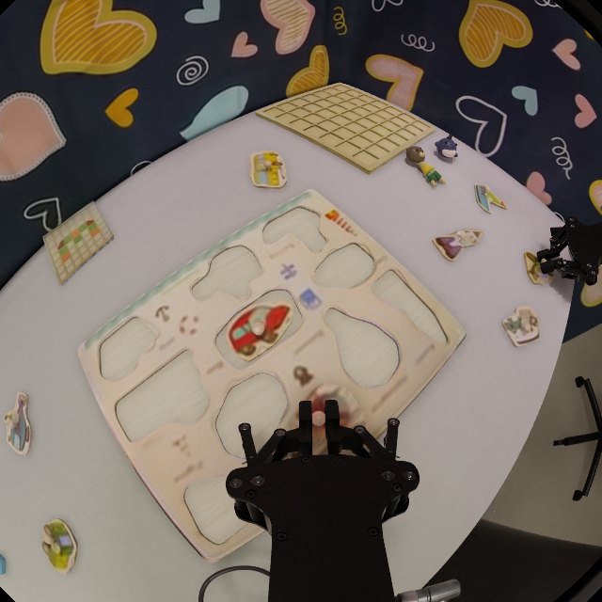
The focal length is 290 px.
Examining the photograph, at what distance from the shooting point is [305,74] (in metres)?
0.389

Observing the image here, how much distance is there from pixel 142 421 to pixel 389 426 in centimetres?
18.2

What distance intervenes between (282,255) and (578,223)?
372 millimetres

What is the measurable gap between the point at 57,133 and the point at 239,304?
0.878 feet

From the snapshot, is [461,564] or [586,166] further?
[586,166]

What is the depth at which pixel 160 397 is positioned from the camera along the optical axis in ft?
0.650

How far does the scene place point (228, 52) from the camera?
10.21 inches

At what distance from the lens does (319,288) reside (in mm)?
243

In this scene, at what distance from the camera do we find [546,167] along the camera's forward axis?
0.297 meters

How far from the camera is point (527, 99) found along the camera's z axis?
0.249 meters

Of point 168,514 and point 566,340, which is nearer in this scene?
point 168,514

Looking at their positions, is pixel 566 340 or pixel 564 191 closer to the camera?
pixel 564 191

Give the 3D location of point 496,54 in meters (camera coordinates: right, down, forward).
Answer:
(0.288, -0.365, 0.236)

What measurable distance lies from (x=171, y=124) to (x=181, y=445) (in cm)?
36.5

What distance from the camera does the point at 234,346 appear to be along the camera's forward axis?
0.217 metres

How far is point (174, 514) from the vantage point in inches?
6.14

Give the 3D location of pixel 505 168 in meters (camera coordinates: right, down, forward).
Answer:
(0.354, -0.228, 0.369)
